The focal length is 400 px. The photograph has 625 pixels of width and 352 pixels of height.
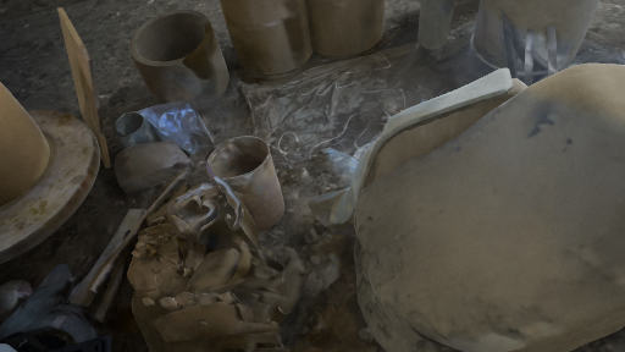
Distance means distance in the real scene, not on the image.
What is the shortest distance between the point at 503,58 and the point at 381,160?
0.697 m

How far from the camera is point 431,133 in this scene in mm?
726

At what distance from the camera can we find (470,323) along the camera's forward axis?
1.981 feet

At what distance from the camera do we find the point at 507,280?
57.8cm

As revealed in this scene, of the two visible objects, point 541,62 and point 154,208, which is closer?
point 154,208

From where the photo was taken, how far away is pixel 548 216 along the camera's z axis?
56.2 cm

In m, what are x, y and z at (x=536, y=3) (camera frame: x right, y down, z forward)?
(0.567, -0.437, 1.021)

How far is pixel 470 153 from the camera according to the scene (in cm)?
68.8

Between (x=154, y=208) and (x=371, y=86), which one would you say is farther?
(x=371, y=86)

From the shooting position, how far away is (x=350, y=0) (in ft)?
3.979

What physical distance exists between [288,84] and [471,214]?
34.17 inches

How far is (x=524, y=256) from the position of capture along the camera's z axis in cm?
56.9

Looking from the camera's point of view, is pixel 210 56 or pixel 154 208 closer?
pixel 154 208

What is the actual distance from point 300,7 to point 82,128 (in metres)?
0.718

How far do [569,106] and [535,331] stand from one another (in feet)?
1.059

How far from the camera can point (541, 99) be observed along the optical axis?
2.056 feet

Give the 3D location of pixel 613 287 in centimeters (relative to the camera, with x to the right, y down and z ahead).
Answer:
(37.6, 14.0, 50.5)

